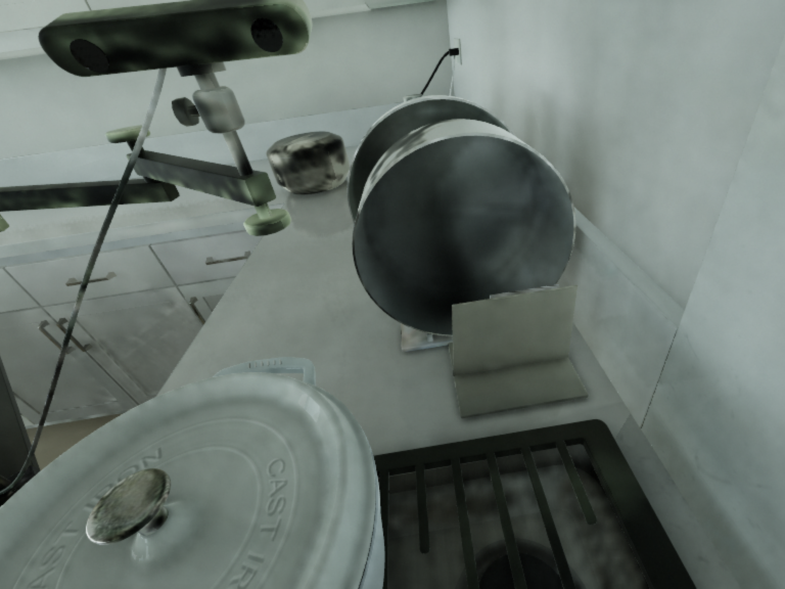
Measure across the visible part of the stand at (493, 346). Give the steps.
Physical size ~ 14.0 cm
Opposite edges: (486, 299), (504, 410)
Apparent size = sqrt((504 - 486)**2 + (410 - 299)**2) = 112 px
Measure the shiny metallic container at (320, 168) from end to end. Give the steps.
Physical size ~ 23.8 cm
Opposite edges: (273, 172), (346, 154)
Apparent size = sqrt((346 - 273)**2 + (172 - 154)**2) = 75 px
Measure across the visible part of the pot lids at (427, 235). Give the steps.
Physical size ~ 29.0 cm
Opposite edges: (356, 271), (557, 170)
Apparent size = sqrt((557 - 356)**2 + (271 - 170)**2) = 225 px
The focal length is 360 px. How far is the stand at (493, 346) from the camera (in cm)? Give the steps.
Depth = focal length * physical size / apparent size = 360 * 14.0 / 112 = 45.0 cm
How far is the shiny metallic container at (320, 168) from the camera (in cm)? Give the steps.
Depth = focal length * physical size / apparent size = 360 * 23.8 / 75 = 114.2 cm
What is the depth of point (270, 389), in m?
0.28
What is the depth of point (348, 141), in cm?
166.2
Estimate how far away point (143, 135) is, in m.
0.31
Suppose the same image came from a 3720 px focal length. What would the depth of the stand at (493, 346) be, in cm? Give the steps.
Depth = focal length * physical size / apparent size = 3720 * 14.0 / 112 = 465.0 cm
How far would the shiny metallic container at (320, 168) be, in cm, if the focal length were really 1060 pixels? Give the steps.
Depth = focal length * physical size / apparent size = 1060 * 23.8 / 75 = 336.4 cm
